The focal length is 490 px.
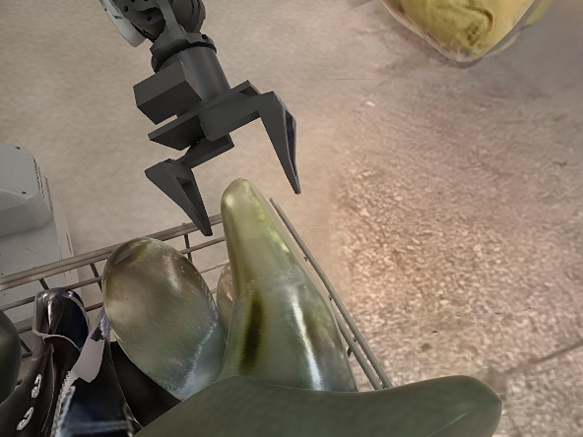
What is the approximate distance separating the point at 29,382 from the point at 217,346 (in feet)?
0.606

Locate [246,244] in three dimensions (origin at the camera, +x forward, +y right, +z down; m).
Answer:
(0.403, -0.037, 0.022)

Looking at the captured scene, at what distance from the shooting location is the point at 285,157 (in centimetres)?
42.7

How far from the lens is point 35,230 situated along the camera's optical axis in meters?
1.335

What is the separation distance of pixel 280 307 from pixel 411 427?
13.4 cm

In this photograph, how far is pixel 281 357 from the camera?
1.334 feet

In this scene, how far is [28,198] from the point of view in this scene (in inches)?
49.63

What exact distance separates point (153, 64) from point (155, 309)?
229 millimetres

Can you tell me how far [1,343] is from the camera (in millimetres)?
437

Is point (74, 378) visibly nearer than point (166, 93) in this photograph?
No

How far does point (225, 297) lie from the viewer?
0.493 m

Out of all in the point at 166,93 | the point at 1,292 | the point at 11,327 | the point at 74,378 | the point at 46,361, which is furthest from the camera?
the point at 1,292

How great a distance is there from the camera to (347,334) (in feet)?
1.487

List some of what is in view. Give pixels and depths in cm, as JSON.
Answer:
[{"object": "grey wire basket", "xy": [3, 280], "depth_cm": 46.2}]

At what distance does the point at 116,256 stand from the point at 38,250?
3.251 feet

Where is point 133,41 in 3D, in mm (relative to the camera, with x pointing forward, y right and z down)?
(471, -151, -168)

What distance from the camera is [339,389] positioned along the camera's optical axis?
408 mm

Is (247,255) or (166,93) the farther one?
(247,255)
